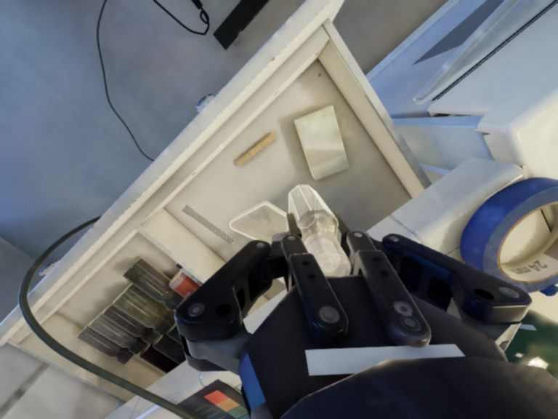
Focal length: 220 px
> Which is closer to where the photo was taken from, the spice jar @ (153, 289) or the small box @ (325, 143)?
The small box
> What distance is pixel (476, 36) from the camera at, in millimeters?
303 millimeters
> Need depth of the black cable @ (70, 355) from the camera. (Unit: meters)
0.261 meters
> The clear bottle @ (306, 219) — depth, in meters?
0.140 meters
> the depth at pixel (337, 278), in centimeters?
9.7 centimeters
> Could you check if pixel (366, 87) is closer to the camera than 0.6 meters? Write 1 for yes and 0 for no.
1
